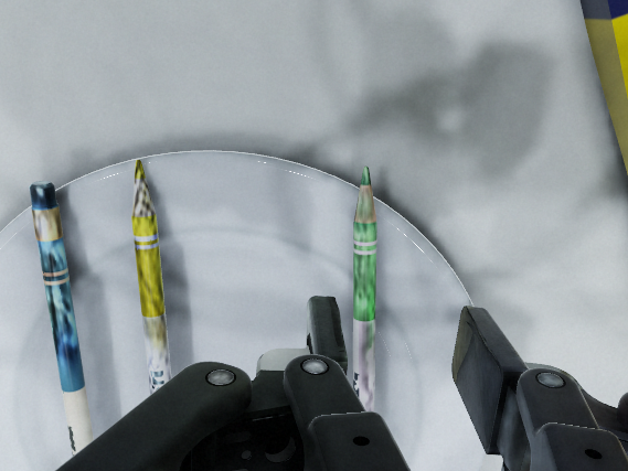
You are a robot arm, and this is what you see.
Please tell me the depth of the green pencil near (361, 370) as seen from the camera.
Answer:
20.0 cm
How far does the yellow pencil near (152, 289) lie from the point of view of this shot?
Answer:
19.0 cm
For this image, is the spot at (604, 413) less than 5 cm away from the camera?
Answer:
no
